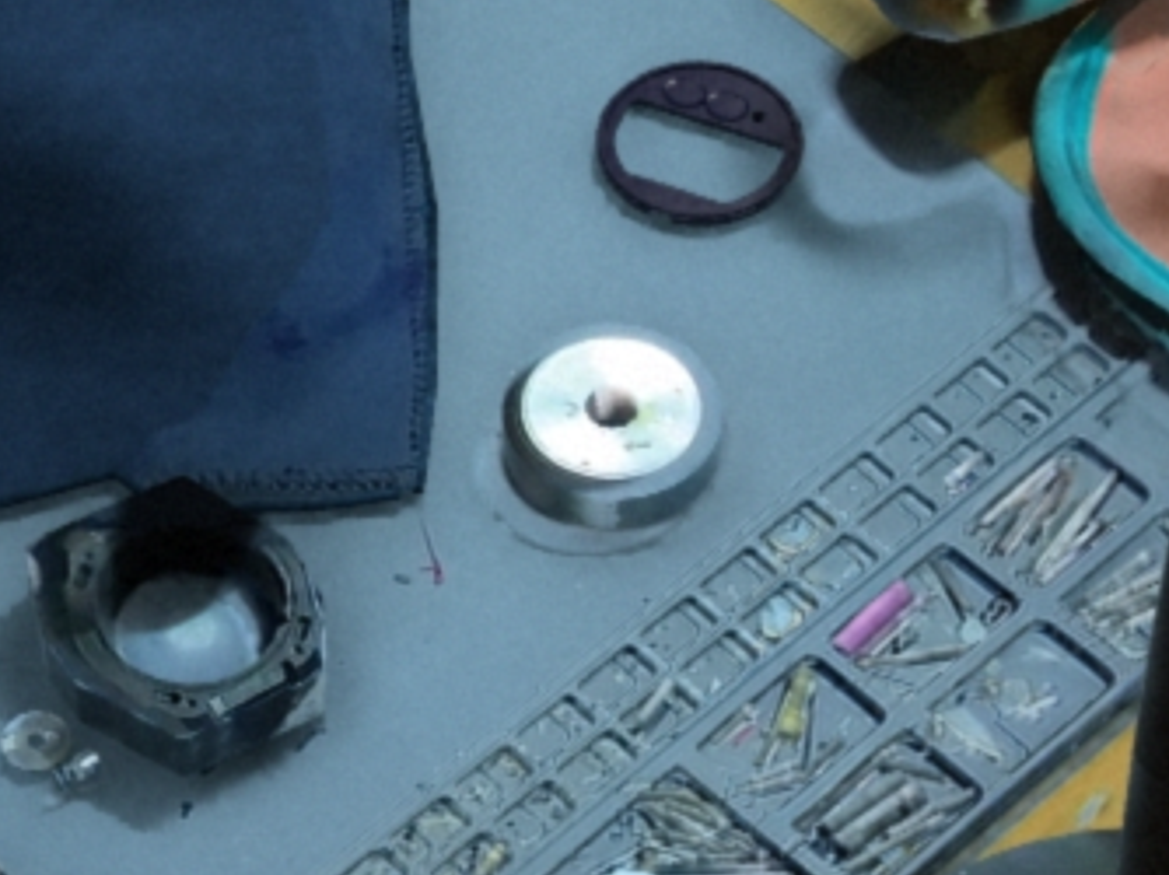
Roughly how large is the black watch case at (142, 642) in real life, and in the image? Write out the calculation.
Actual span ≈ 4.3 cm
Edge pixels: (53, 682), (307, 571)
Span in the image = √((307 − 53)² + (682 − 571)²) = 277 px
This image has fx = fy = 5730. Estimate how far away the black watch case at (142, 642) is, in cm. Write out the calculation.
Depth = focal length × actual span ÷ span in the image = 5730 × 4.3 ÷ 277 = 88.9 cm
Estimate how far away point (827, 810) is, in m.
0.87
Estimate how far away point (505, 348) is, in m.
0.93
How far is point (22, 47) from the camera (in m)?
0.96
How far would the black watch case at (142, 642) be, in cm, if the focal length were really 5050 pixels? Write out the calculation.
Depth = focal length × actual span ÷ span in the image = 5050 × 4.3 ÷ 277 = 78.4 cm
